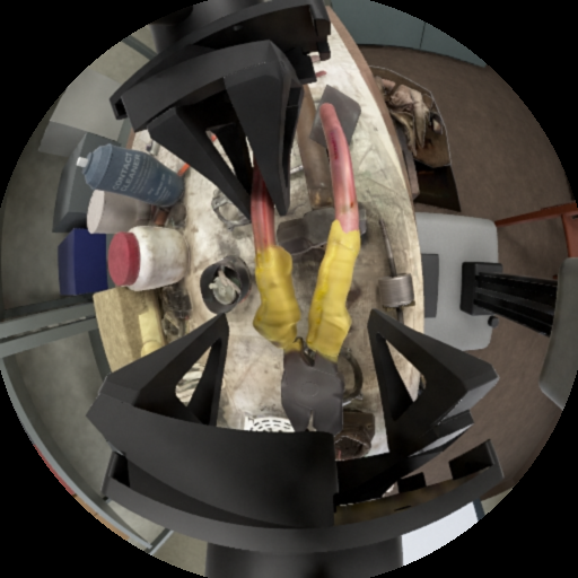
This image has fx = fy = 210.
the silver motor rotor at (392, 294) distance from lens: 8.2 in.
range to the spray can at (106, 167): 6.3 in.
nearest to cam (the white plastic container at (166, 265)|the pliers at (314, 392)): The pliers.
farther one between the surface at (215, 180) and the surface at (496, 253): The surface at (496, 253).
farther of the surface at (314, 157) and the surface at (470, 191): The surface at (470, 191).
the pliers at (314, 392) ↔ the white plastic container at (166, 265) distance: 10.8 in.
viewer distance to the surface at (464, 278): 18.8 in.
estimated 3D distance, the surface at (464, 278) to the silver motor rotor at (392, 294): 20.0 in.
